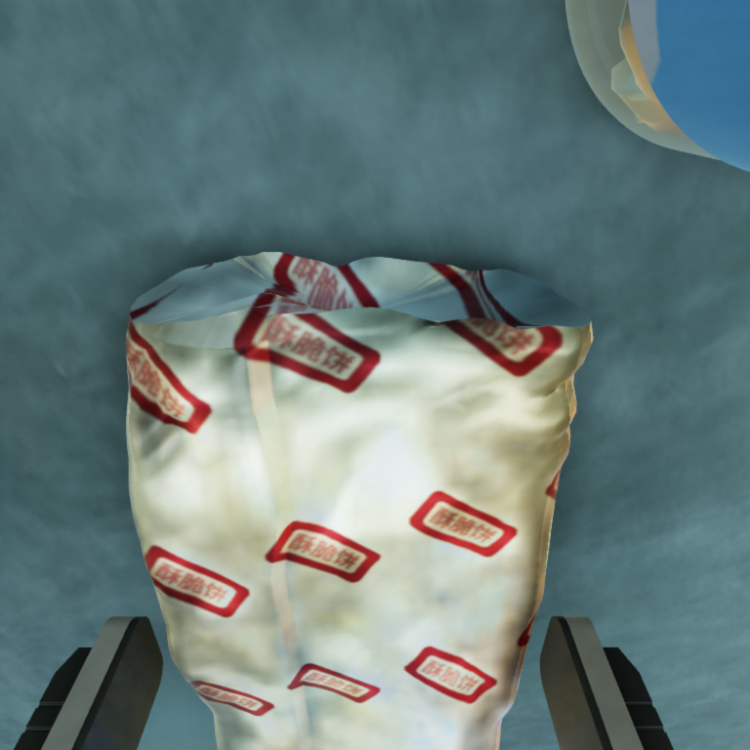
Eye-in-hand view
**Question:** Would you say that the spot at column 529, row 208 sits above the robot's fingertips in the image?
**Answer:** Yes.

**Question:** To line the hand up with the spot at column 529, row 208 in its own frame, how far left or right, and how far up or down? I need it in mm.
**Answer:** Right: 32 mm / up: 86 mm.

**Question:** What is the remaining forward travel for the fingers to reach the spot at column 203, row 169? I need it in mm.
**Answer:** 19 mm.

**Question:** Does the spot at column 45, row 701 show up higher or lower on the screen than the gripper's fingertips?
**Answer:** Lower.

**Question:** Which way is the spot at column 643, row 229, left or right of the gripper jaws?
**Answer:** Right.

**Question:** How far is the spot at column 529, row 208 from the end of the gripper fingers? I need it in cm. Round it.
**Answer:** 9 cm.

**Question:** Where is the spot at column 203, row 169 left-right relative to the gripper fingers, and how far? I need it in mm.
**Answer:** Left: 24 mm.

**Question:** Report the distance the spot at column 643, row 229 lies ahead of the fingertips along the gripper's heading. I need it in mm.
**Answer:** 18 mm.

